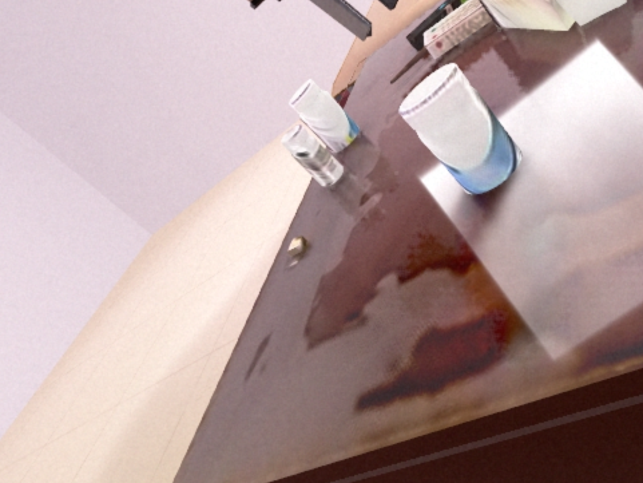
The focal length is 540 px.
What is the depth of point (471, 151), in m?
0.331
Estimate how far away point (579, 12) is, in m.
0.423
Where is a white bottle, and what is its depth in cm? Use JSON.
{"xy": [472, 149], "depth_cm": 33.0}
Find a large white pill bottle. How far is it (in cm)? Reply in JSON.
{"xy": [332, 130], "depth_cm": 62.5}
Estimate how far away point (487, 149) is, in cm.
33.2
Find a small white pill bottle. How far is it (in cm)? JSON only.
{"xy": [325, 165], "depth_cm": 55.8}
